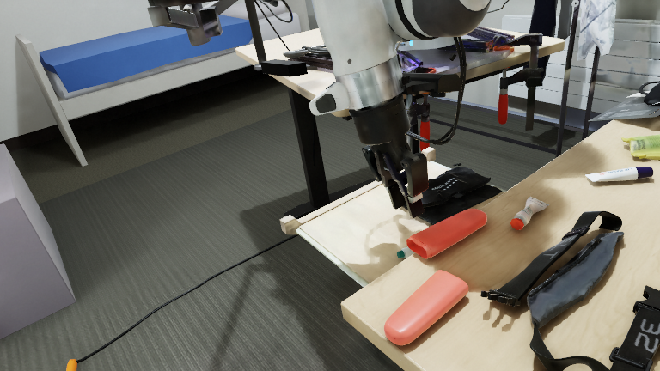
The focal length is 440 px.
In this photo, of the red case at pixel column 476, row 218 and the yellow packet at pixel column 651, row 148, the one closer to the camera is the red case.
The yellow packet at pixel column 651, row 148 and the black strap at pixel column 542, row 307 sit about 42.8 cm from each other.
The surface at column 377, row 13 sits 53.4 cm from the camera.
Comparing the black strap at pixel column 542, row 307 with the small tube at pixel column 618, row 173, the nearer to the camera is the black strap.
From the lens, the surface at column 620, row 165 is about 69.0 cm away.
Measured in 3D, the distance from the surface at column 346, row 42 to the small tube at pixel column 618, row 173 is 44.4 cm.
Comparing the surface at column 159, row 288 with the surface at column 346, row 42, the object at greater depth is the surface at column 159, row 288.
